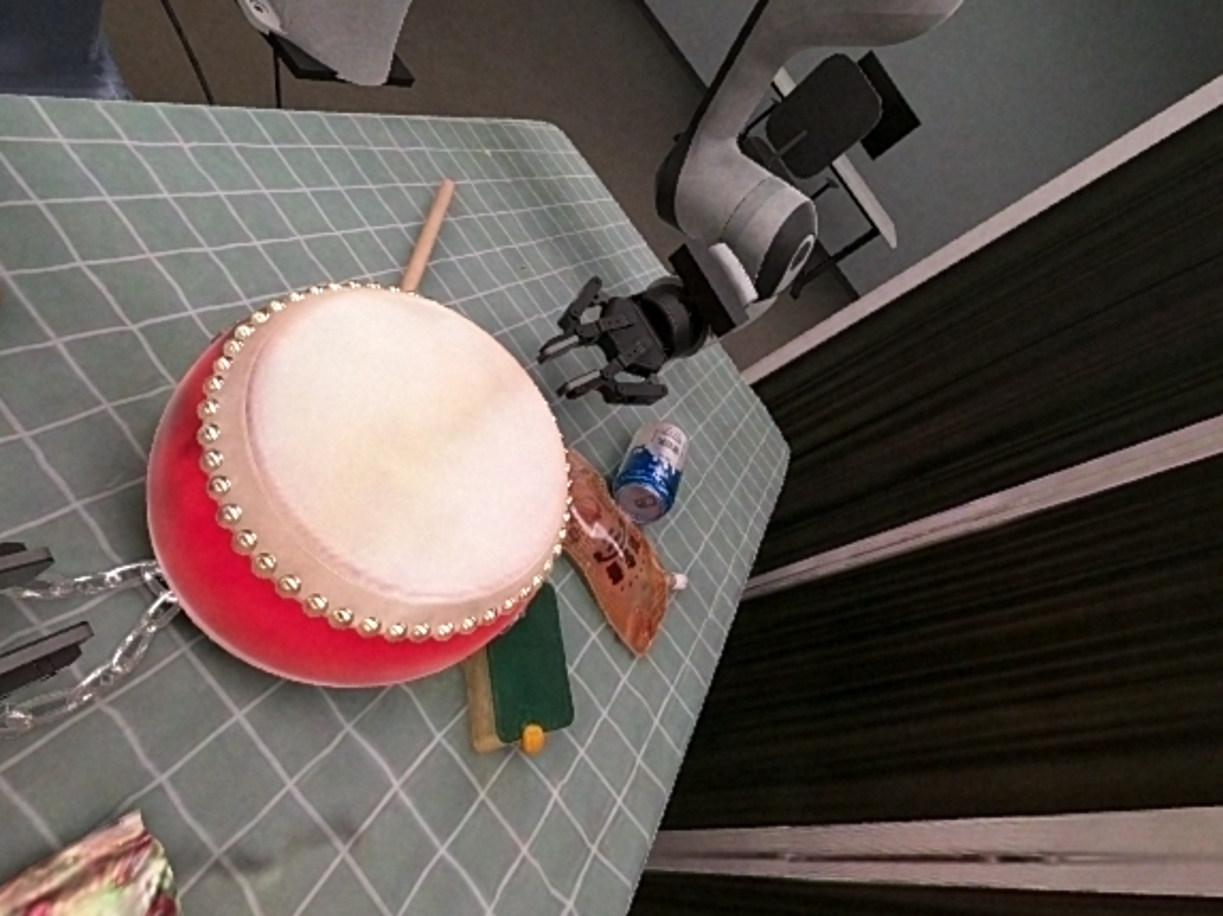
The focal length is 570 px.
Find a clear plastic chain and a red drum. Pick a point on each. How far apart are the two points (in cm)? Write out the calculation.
Clear plastic chain: pixel (41, 588), depth ≈ 27.5 cm
Red drum: pixel (357, 411), depth ≈ 29.5 cm
Difference in the image plane ≈ 16.8 cm
Depth difference = 29.5 - 27.5 = 2.0 cm
Distance = √(difference in the image plane² + depth difference²) = √(16.8² + 2.0²) = 16.9 cm
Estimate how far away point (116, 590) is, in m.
0.300
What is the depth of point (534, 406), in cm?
38.6
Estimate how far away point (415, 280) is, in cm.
53.5
